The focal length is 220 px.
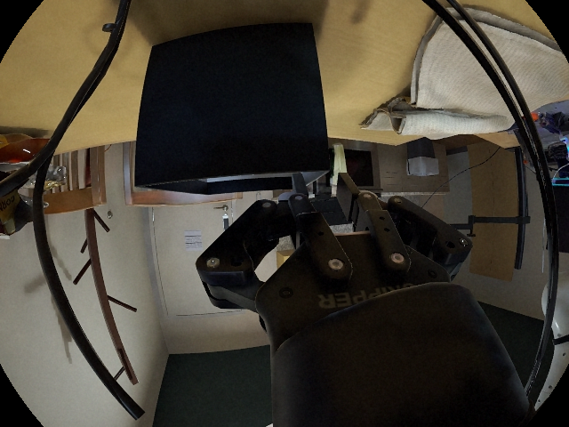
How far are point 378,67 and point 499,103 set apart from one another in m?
0.183

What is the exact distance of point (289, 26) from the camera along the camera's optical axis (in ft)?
0.371

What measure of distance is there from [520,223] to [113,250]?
7.747 ft

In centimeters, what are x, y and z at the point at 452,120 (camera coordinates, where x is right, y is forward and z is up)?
(21.6, 21.1, 12.0)

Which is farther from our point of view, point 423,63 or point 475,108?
point 475,108

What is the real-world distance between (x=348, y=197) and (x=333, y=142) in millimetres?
2015

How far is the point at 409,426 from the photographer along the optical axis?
0.020m

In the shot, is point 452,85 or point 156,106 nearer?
point 156,106

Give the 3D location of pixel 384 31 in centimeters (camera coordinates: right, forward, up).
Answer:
(7.5, 11.4, 13.6)

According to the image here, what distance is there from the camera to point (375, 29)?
0.114 metres

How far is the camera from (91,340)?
0.806m

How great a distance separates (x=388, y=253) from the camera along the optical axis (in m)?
0.079

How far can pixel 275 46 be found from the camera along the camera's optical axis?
114 mm

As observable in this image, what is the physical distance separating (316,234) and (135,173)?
0.115 metres

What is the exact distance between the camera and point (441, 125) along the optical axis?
21.5cm

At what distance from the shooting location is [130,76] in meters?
0.140

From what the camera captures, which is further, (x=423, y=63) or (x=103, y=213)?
(x=103, y=213)
